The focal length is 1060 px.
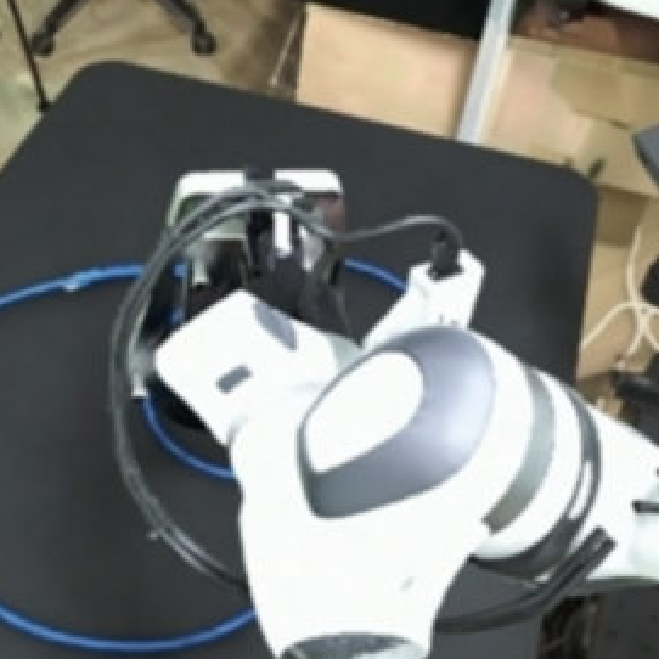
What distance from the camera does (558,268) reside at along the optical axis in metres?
1.225

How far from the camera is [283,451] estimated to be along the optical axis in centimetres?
54.1

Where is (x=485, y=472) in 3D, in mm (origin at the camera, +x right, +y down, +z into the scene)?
(67, 62, 466)

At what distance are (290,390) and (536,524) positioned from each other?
144mm

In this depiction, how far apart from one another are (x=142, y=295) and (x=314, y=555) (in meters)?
0.161

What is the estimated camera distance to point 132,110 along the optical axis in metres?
1.343

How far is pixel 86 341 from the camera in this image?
1.083 m

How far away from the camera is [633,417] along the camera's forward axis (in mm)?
1088

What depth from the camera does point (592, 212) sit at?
4.251 feet

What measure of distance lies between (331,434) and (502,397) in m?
0.081

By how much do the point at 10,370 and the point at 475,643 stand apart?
1.681ft

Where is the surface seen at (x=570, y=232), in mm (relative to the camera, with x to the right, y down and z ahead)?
(284, -115, 1269)

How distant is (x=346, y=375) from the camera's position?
1.655 feet

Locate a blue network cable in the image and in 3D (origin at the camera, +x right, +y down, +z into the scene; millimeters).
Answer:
[198,638], at (-109, 254, 877)

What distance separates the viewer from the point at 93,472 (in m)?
0.980
